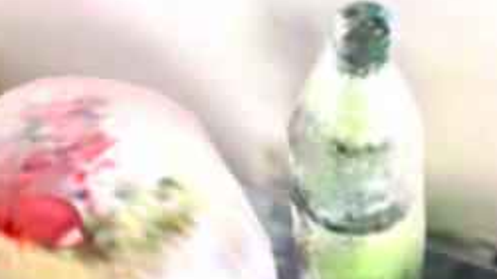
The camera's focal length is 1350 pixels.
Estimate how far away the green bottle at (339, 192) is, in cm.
67.5
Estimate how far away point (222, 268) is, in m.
0.66
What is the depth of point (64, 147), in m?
0.64
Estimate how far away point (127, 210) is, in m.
0.63
